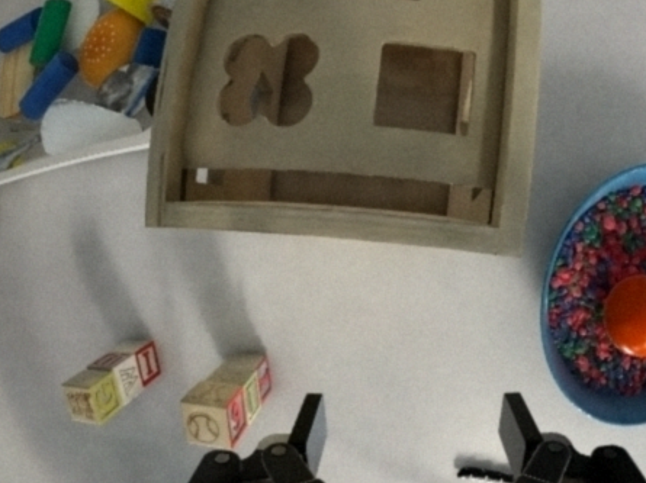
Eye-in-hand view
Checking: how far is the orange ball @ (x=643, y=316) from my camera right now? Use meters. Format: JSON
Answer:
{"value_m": 0.173}
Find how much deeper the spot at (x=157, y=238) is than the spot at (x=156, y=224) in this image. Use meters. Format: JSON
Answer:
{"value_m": 0.156}
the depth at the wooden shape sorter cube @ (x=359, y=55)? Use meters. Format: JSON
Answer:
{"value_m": 0.142}
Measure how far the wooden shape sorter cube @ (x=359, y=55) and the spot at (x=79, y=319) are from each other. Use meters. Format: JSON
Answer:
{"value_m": 0.332}
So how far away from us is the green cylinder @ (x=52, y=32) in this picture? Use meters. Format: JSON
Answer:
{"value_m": 0.281}
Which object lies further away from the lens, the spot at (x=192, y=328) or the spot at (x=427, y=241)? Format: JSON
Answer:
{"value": "spot at (x=192, y=328)"}
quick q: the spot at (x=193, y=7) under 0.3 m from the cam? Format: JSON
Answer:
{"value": true}
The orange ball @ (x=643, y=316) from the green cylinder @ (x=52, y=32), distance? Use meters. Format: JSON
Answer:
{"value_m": 0.497}
